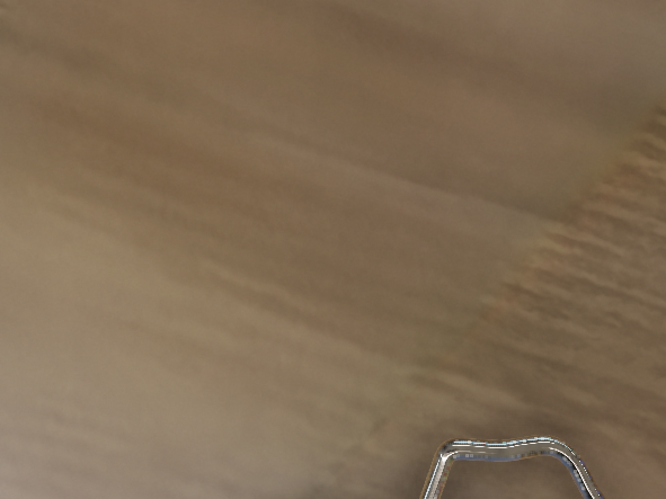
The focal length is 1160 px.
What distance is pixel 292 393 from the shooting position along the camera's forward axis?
19.8 cm

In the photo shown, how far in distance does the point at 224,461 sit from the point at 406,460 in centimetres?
3.1

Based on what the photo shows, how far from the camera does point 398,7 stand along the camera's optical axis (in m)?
0.20

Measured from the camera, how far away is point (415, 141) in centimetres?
20.2

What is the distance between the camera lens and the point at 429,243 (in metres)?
0.20

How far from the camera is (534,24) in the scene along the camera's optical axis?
0.20 meters

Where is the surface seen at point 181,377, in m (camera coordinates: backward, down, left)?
(-0.199, 0.022, 0.026)

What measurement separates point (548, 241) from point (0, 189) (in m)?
0.10

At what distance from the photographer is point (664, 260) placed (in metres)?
0.20

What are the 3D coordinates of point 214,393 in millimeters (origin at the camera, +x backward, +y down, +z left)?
(-198, 24, 20)

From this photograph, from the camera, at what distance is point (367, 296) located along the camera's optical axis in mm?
200

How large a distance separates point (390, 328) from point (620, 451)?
0.144 ft

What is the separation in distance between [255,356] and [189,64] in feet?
0.17

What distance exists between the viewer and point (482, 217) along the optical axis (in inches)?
7.90
